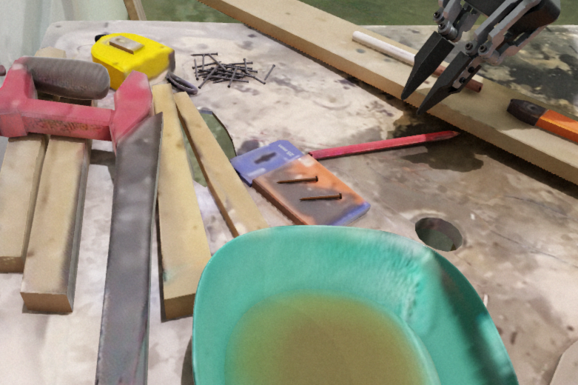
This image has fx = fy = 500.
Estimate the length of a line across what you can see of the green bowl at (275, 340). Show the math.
True size ≈ 17.2 cm
Edges: (192, 365), (512, 365)
Apparent size = 512 - 192 = 320 px
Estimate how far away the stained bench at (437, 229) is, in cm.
40.8
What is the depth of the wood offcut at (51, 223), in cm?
35.0
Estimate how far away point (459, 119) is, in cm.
49.9
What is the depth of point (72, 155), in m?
0.410
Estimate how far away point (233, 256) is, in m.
0.311
